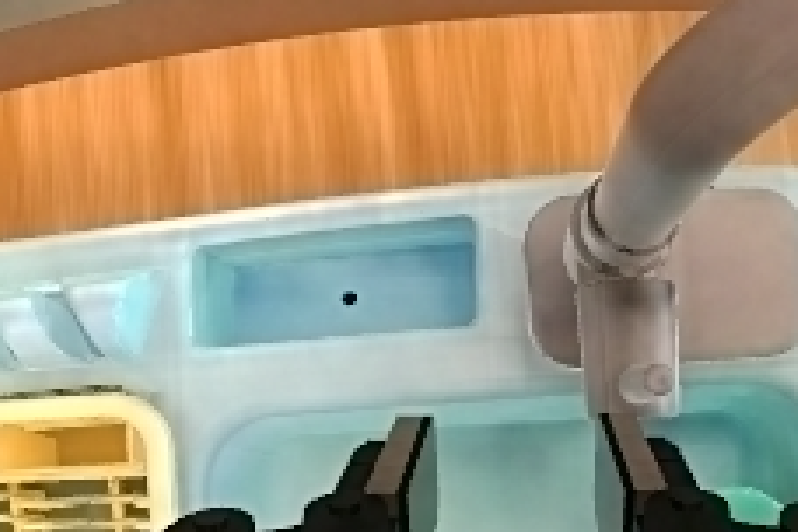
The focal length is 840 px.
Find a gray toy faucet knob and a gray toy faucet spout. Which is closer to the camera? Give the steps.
Gray toy faucet knob: pixel (631, 383), depth ≈ 19.0 cm
Gray toy faucet spout: pixel (701, 106), depth ≈ 11.2 cm
Comparison: 11.2 < 19.0
Closer to the camera: gray toy faucet spout
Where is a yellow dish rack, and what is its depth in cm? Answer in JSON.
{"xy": [82, 446], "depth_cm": 29.9}
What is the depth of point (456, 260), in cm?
29.8
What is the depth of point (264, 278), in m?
0.301
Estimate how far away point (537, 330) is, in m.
0.249
